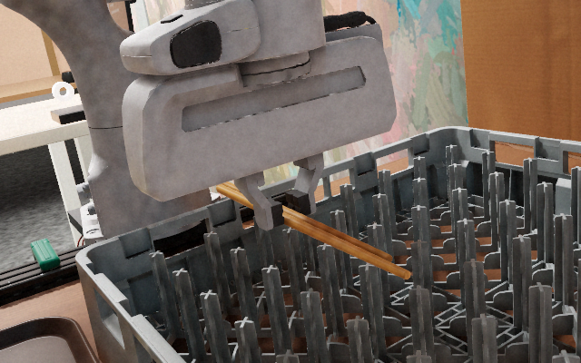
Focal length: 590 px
ok so pixel (x=230, y=127) and pixel (x=178, y=200), which one is further away from the camera in this shot
A) pixel (x=178, y=200) B) pixel (x=230, y=127)
A)
Figure out whether pixel (x=272, y=270) or pixel (x=516, y=195) is nearer the camera.
A) pixel (x=272, y=270) B) pixel (x=516, y=195)
A)
What's the camera's distance to pixel (x=536, y=21)?
A) 191 centimetres B) 87 centimetres
B)
